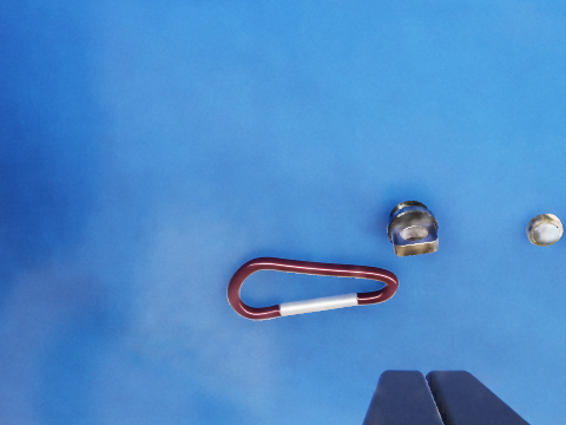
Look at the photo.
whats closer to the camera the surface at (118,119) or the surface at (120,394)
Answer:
the surface at (118,119)
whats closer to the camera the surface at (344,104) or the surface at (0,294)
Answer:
the surface at (344,104)
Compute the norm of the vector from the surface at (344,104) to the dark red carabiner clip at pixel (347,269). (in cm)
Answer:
4.8 centimetres
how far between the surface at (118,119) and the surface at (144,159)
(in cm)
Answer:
1.2 centimetres
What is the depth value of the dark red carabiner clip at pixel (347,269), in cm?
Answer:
23.5 centimetres
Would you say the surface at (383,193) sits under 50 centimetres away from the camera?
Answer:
yes
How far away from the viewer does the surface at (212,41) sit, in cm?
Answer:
19.9 centimetres
